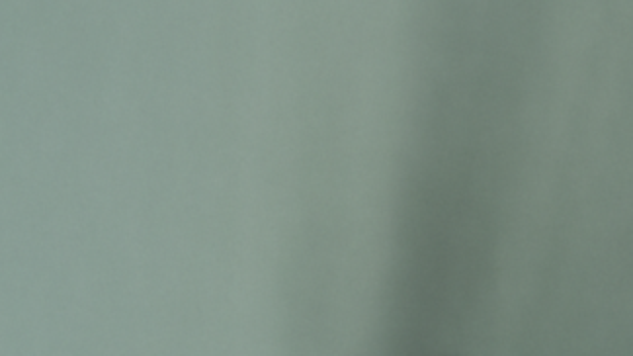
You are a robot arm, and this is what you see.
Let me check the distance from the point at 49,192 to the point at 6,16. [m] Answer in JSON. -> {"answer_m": 0.036}
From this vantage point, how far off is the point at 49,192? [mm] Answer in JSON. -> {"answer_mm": 124}
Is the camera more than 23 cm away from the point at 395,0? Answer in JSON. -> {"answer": false}
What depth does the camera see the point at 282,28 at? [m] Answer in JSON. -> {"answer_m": 0.106}
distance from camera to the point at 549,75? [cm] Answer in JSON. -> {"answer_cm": 9.1}
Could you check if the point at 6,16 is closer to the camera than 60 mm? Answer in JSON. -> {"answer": false}
